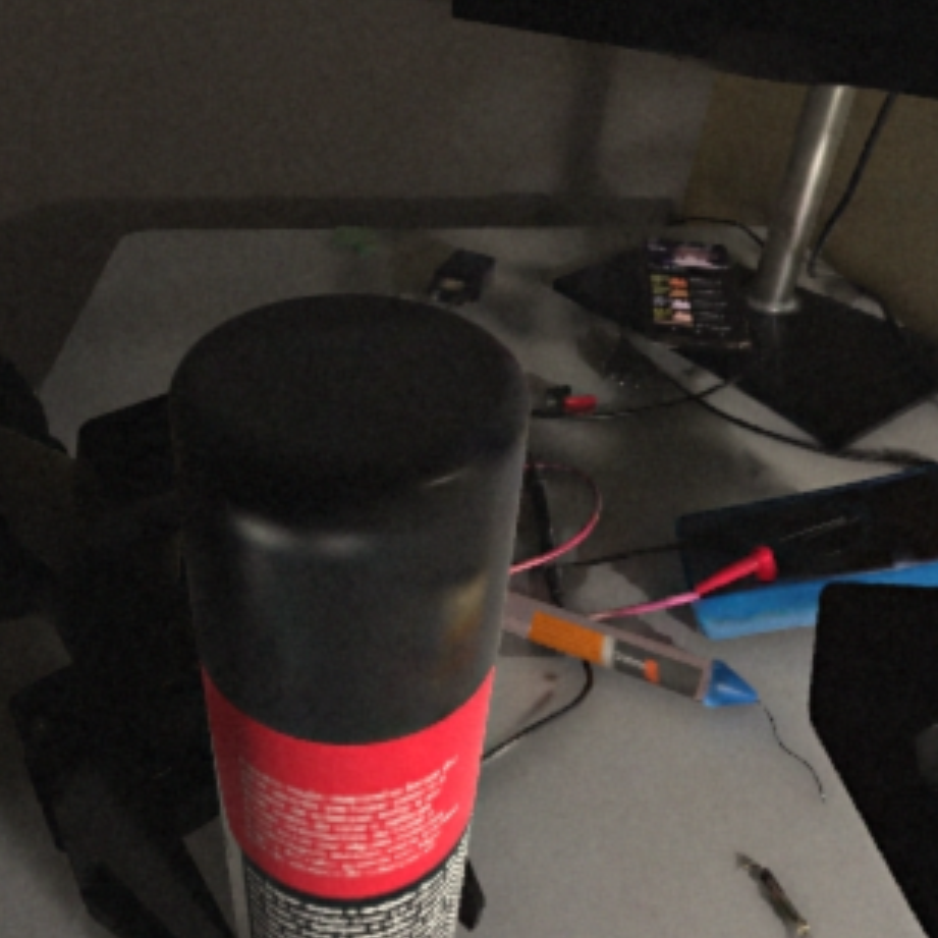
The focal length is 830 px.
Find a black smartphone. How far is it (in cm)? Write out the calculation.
Position in the image: (685, 291)
Edges: (642, 296), (739, 296)
Size in pixels = 739 - 642 = 97 px
Physical size: about 7.5 cm
Depth = focal length * physical size / size in pixels = 830 * 7.5 / 97 = 64.2 cm
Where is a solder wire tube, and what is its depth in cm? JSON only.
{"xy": [640, 652], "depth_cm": 36.5}
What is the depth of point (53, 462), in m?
0.279
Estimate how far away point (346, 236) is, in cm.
80.5
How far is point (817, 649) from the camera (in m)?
0.078
